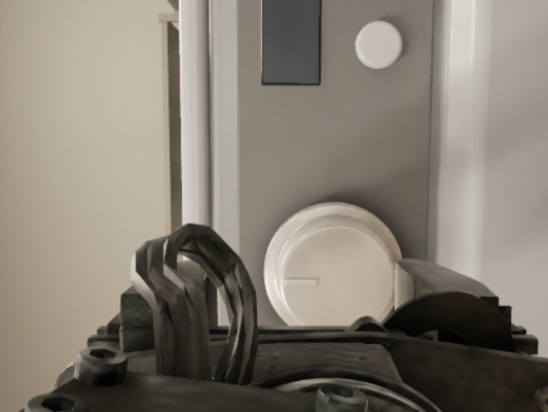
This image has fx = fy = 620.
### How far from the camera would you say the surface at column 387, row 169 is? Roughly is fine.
The camera is 9 inches from the surface at column 387, row 169.

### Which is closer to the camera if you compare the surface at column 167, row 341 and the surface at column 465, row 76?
Closer: the surface at column 167, row 341

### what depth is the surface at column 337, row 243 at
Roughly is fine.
About 8 inches.

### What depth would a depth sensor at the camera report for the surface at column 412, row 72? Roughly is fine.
The depth is 9 inches.

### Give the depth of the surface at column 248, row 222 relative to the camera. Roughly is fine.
Depth: 9 inches.

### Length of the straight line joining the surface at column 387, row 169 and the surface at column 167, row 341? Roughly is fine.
Roughly 6 inches.

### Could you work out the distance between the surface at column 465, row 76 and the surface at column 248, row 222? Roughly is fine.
Somewhere around 4 inches.

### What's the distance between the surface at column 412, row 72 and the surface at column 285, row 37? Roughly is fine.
Around 2 inches, point to point.

